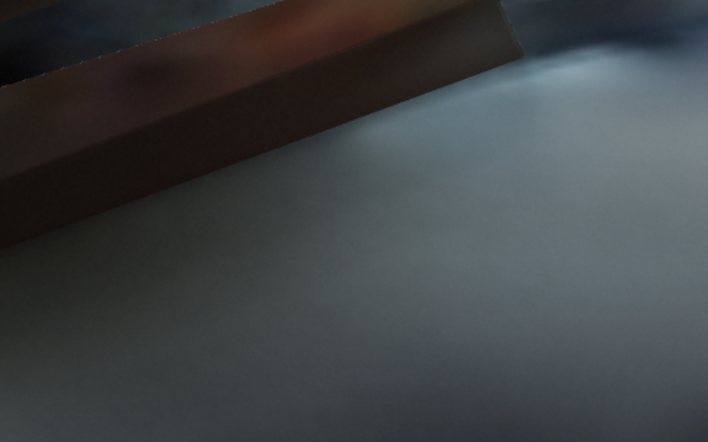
Camera-to-spot at pixel (x=103, y=185) range? -> 1.32 m
Could you work out the distance between the spot at pixel (x=391, y=93) and the spot at pixel (x=374, y=42)? -> 0.07 m
From this vantage point, how far off is the spot at pixel (x=98, y=86)? -> 1.28 m
How much distance separates the camera from the spot at pixel (x=233, y=70)? -> 1.26 m
